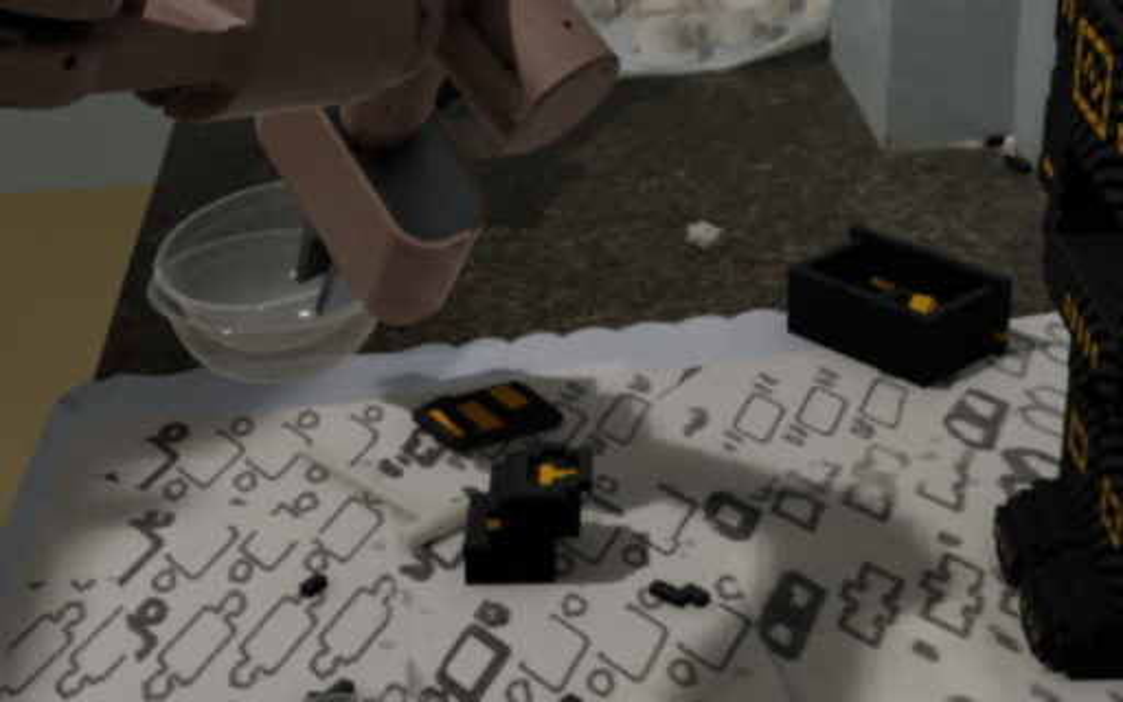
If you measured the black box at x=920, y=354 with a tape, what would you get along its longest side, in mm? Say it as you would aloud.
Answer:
One hundred forty millimetres.
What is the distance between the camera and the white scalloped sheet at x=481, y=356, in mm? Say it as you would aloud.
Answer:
One thousand one hundred sixty-one millimetres.
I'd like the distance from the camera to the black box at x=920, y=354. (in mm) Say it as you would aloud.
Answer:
One thousand ninety-four millimetres.
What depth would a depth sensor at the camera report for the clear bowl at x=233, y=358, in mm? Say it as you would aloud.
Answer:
One thousand one hundred three millimetres.
